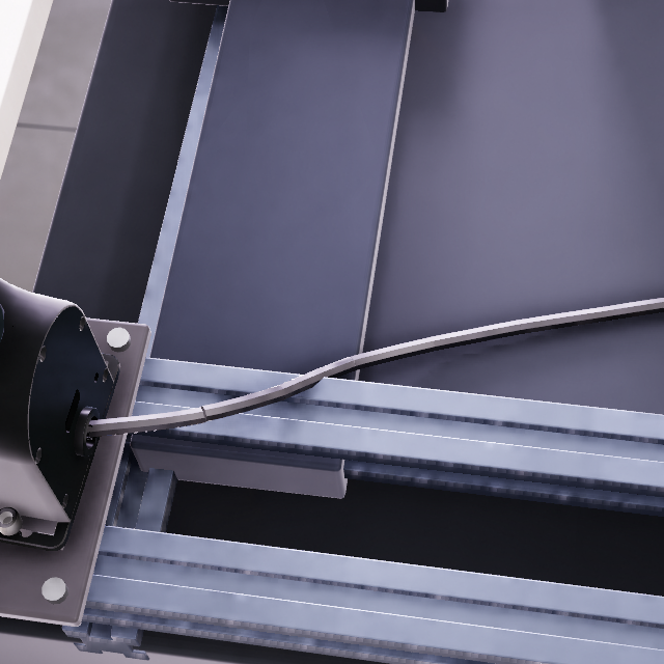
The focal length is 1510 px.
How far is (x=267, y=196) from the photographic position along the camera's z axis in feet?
2.121

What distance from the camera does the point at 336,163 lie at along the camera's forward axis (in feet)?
2.140

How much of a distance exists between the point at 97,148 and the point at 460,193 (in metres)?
0.176

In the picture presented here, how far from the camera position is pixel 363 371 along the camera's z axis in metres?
0.619

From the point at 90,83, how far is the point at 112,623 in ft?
0.912

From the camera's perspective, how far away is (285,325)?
0.617m

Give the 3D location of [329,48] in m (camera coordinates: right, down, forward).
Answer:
(-0.001, -0.129, 0.682)

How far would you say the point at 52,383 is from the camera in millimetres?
504

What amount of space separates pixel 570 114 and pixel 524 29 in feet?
0.172

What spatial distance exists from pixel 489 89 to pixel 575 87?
1.52 inches

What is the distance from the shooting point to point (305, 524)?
615 mm

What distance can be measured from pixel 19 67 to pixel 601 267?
0.290m

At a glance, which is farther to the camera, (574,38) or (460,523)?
(574,38)

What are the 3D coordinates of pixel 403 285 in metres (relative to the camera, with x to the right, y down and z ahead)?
(0.030, -0.020, 0.637)

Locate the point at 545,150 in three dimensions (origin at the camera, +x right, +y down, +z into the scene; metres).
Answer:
(0.094, -0.080, 0.664)

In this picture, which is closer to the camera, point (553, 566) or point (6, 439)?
point (6, 439)

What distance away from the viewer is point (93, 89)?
725 mm

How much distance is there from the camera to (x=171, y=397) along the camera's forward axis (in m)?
0.599

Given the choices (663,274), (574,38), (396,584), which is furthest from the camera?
(574,38)

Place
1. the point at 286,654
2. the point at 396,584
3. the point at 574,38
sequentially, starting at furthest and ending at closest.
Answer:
the point at 574,38
the point at 286,654
the point at 396,584

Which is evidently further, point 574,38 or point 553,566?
point 574,38

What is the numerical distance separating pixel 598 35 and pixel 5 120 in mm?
277

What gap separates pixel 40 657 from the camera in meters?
0.630
